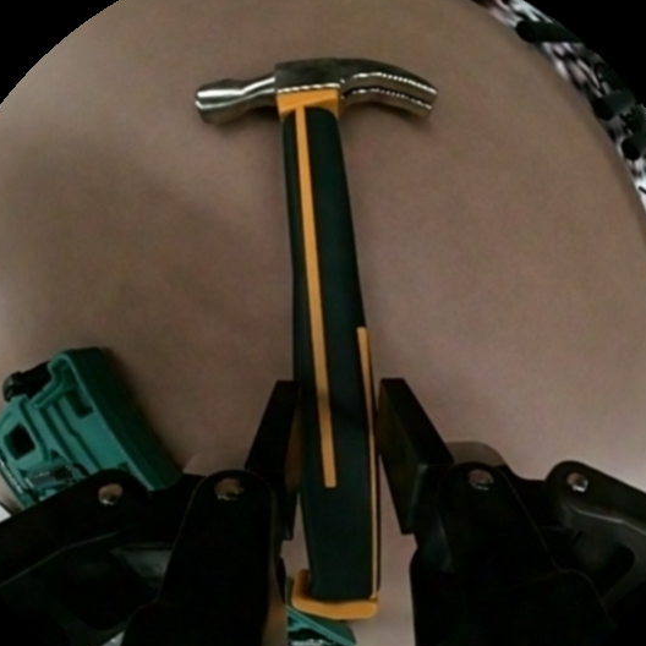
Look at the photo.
**Need the closer of pixel (230, 374) and the hammer at (337, 355) to the camera.**
The hammer at (337, 355).

**How far apart are the hammer at (337, 355) and pixel (255, 147) in real space, point to point?**
~119mm.

**depth of pixel (319, 576)**
~77mm.

**Estimate depth: pixel (349, 94).**
~106mm.

**For the log: distance between pixel (349, 94) and pixel (230, 374)?**
~164mm.

**Say the depth of pixel (308, 536).**
~80mm.

**Determine the distance from pixel (121, 250) to pixel (319, 576).**
~199mm.

**Give the 3D distance separating pixel (308, 536) and pixel (280, 301).**
~110mm.

